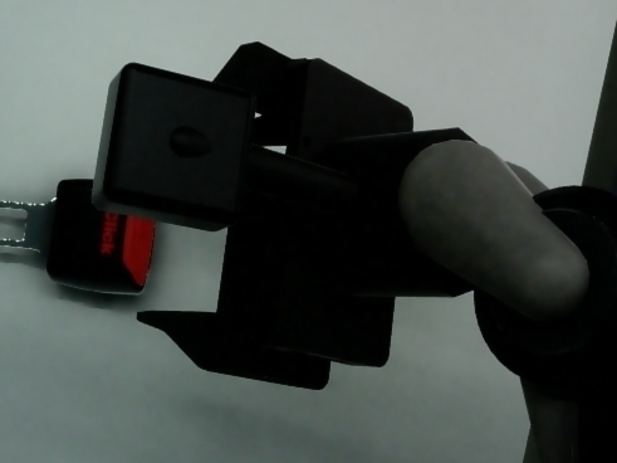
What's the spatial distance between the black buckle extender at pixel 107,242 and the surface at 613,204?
It's about 0.260 meters.
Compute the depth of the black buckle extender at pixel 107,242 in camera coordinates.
The black buckle extender at pixel 107,242 sits about 0.482 meters away.
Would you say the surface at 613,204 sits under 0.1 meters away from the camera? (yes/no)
no
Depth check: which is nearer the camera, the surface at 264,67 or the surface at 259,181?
The surface at 259,181 sits closer.
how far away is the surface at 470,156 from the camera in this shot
About 0.324 meters from the camera.
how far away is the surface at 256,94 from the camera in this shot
Roughly 0.389 meters.
